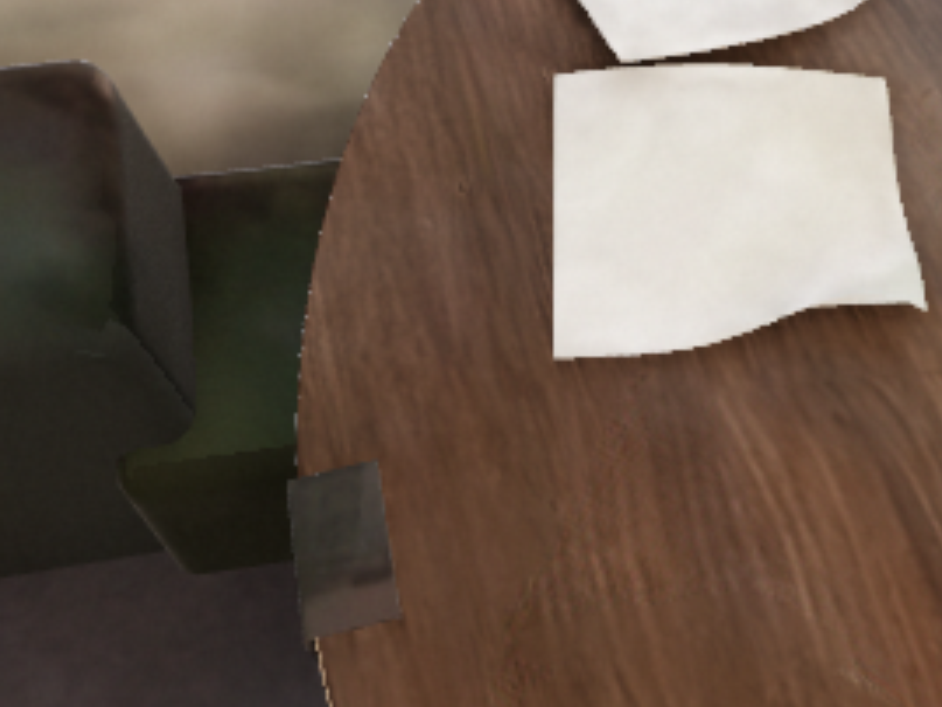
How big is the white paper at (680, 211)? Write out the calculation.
Actual size ≈ 12.2 cm
Edges: (554, 211), (903, 211)
Size in the image = 903 − 554 = 349 px
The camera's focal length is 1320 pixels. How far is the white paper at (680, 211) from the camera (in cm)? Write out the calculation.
Distance from the camera = focal length × actual size / size in the image = 1320 × 12.2 / 349 = 46.1 cm
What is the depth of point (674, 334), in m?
0.43
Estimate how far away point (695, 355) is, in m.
0.43
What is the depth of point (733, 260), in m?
0.45
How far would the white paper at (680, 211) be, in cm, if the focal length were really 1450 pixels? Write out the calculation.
Distance from the camera = focal length × actual size / size in the image = 1450 × 12.2 / 349 = 50.7 cm
